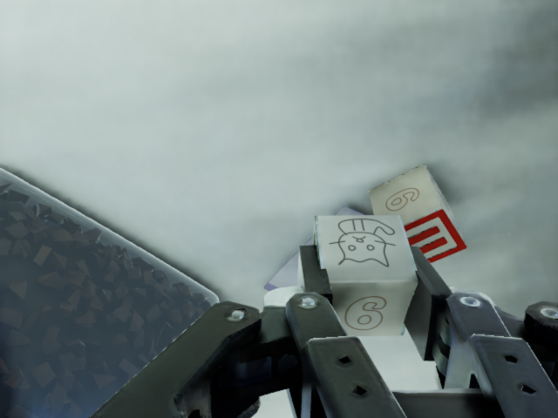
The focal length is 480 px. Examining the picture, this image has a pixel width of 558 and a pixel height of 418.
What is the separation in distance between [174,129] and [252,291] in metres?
0.116

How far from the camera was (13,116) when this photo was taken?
0.653ft

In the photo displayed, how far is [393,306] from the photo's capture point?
0.153 m

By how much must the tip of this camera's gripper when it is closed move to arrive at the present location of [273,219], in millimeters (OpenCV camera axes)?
(-30, -17, 71)

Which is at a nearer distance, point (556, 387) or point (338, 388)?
point (338, 388)

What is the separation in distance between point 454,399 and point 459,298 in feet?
0.120

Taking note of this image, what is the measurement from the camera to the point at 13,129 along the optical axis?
0.203 metres

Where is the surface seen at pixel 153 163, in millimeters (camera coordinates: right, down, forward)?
(-57, -21, 217)

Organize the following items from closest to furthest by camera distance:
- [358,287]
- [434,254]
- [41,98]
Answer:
[358,287]
[41,98]
[434,254]

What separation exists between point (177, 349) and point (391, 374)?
0.926ft

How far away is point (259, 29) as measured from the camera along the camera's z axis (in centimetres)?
17.7

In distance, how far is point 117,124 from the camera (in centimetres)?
20.3

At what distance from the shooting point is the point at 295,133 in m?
0.208

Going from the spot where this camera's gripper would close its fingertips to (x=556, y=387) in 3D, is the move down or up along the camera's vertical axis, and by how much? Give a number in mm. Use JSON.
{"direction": "down", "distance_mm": 23}

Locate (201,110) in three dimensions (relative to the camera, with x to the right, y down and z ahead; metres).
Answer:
(-0.032, -0.041, 0.199)

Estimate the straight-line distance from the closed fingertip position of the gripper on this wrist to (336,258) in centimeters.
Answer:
2.3

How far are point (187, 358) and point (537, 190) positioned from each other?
20.1cm

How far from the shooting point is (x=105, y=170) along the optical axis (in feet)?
0.719

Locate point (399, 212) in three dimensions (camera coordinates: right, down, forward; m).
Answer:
(0.053, 0.001, 0.210)

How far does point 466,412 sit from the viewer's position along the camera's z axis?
0.303ft

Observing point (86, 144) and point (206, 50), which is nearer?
point (206, 50)

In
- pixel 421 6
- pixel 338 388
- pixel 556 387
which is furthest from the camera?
pixel 421 6

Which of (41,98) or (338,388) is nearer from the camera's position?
(338,388)

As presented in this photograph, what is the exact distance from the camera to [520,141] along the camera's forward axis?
0.701 ft

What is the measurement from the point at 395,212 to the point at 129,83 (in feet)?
0.406

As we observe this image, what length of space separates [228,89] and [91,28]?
0.178 ft

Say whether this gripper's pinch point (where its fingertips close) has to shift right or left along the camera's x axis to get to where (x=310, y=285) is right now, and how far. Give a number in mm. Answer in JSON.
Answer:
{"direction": "left", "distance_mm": 18}
